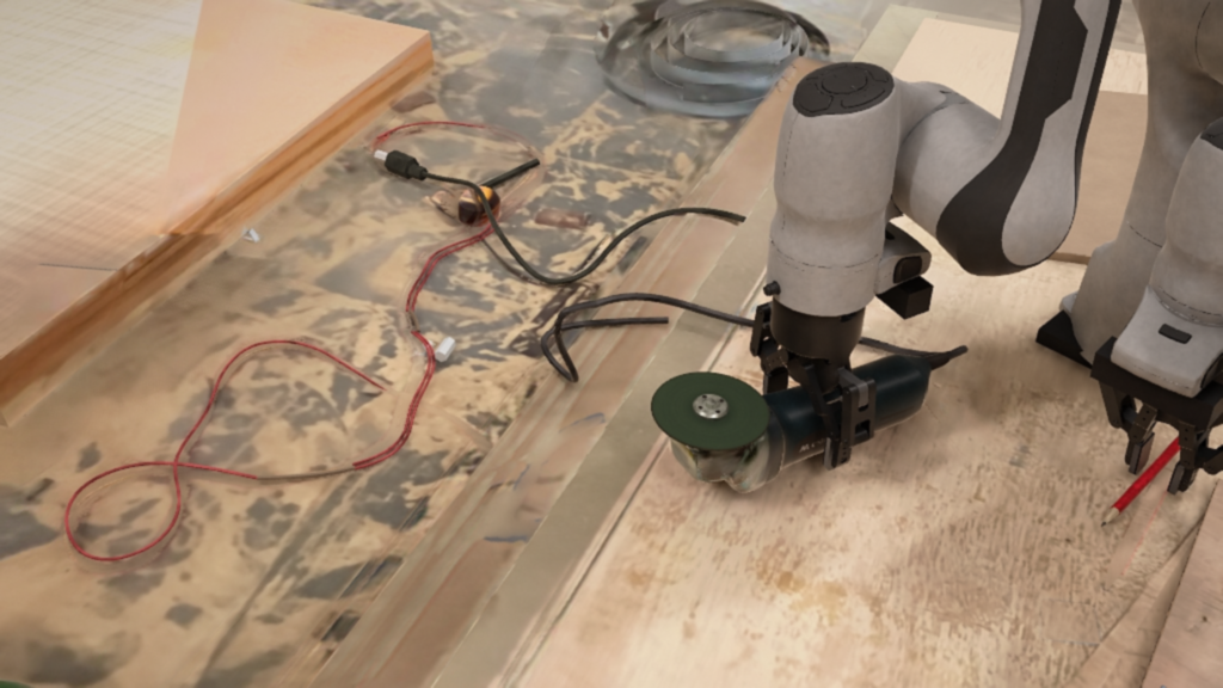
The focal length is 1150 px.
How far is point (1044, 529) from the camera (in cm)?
95.3
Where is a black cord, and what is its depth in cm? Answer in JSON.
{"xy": [561, 348], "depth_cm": 124.8}
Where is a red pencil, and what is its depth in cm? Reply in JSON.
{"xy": [1149, 477], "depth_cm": 98.6}
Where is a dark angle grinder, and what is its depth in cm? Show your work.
Location: (705, 415)
Edges: (712, 372), (771, 480)
Apparent size = √((771 - 712)² + (480 - 372)²) = 123 px
Actual size ≈ 10.4 cm
Distance from the camera = focal length × actual size / apparent size = 1150 × 10.4 / 123 = 97.2 cm
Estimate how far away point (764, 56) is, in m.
2.06
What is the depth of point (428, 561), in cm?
112.3
